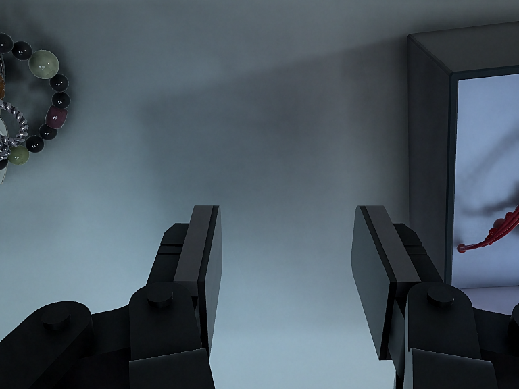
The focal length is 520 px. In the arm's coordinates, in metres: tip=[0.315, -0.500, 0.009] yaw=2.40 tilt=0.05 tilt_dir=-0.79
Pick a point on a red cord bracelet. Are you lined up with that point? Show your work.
Red cord bracelet: pixel (499, 223)
Spot straight below the gripper: (289, 143)
Error right in the image ≈ 0.082 m
Error up in the image ≈ -0.025 m
Image right, in the arm's axes = (cos(yaw), sin(yaw)) = (cos(2.40), sin(2.40)) = (-0.737, 0.675)
Image up, in the arm's axes = (-sin(yaw), cos(yaw)) = (-0.675, -0.737)
Move = error right × image right + error up × image up = 0.082 × (-0.737, 0.675) + (-0.025) × (-0.675, -0.737) = (-0.044, 0.074) m
Goal = tip + move = (0.315, -0.500) + (-0.044, 0.074) = (0.271, -0.426) m
Distance to move = √((-0.044)² + 0.074²) = 0.086 m
Lined up (within 0.02 m)? 0.086 ≥ 0.02, so no
